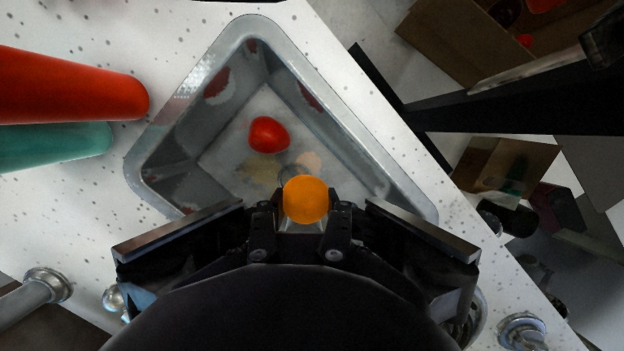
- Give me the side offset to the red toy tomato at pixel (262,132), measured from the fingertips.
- Left 1.7 inches
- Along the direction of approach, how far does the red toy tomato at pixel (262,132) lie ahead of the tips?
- Around 1.2 inches
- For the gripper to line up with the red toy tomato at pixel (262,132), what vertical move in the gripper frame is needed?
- Up 2.1 inches
